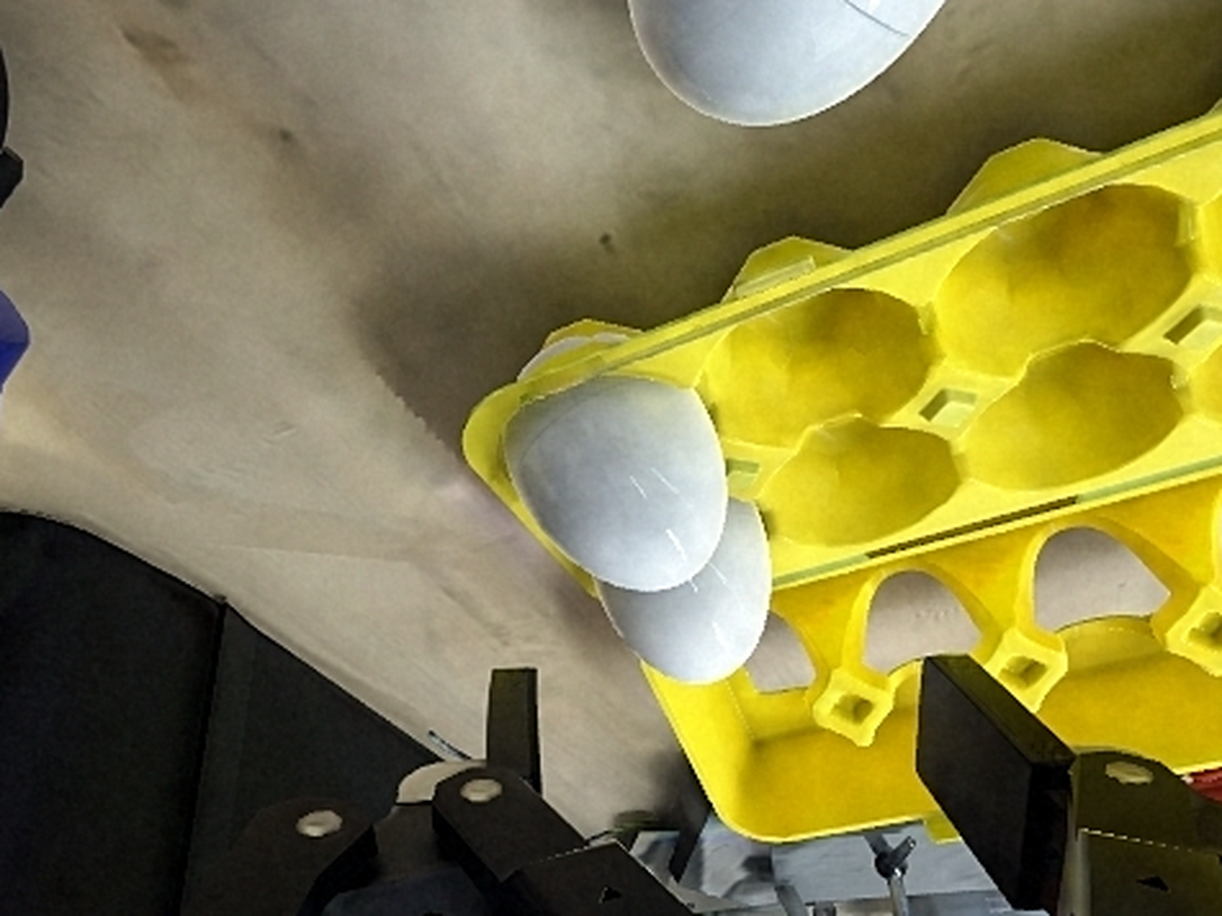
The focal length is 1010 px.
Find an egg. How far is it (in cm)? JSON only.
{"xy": [567, 448], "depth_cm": 20.7}
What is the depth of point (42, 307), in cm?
23.5
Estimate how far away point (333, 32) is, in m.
0.181
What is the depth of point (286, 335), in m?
0.243
